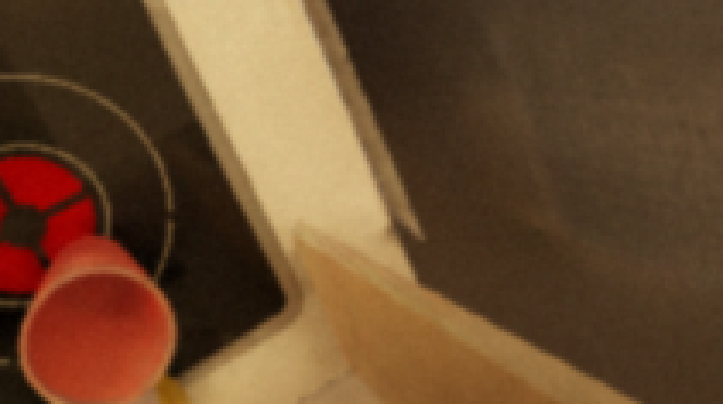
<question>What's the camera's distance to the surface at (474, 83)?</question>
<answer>39.2cm</answer>
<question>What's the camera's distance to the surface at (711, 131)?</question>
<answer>30.8cm</answer>
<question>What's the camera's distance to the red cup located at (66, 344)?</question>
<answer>15.1cm</answer>
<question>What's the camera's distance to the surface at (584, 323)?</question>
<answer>45.6cm</answer>
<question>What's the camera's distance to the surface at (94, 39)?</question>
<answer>15.8cm</answer>
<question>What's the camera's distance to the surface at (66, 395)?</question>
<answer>13.3cm</answer>
